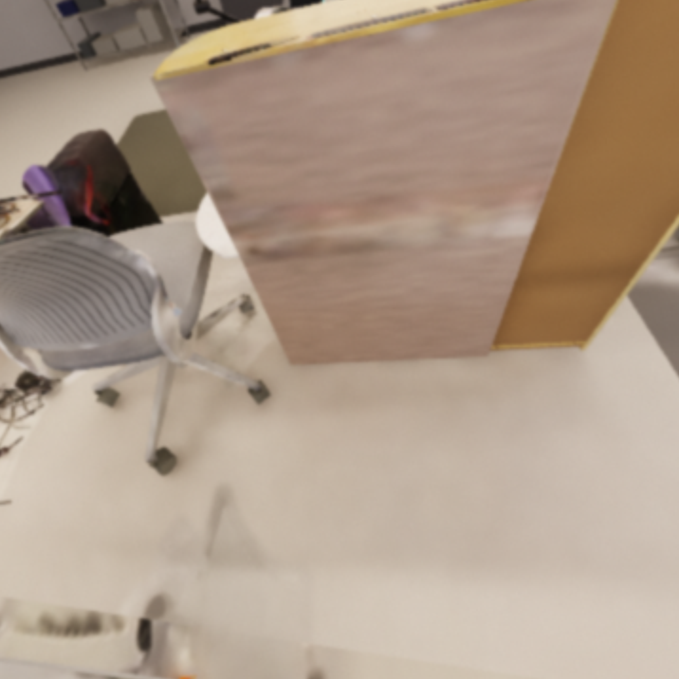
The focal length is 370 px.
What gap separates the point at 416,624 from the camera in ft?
3.295

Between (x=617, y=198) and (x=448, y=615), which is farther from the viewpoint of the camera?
(x=448, y=615)

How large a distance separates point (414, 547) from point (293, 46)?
1092mm

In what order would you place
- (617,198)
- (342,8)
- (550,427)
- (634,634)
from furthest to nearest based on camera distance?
1. (550,427)
2. (634,634)
3. (617,198)
4. (342,8)

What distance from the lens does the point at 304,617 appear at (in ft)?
3.343

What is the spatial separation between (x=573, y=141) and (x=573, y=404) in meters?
0.773

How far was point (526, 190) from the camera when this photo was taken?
2.269 feet

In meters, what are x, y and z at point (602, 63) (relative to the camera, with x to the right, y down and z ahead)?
(0.368, -0.409, 0.504)

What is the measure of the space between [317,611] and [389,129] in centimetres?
104.8

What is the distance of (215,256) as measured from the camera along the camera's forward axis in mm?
1589

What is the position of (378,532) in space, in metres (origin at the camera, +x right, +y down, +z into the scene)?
(0.069, 0.422, 1.082)

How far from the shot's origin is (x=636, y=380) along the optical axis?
3.938 ft

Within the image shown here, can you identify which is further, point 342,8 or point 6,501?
point 6,501

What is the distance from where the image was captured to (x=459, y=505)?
1.096 meters

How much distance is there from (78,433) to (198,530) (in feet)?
1.833

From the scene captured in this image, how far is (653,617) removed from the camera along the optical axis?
0.992m

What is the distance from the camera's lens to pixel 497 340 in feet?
3.928

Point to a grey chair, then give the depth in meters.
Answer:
(65, 311), 0.696 meters
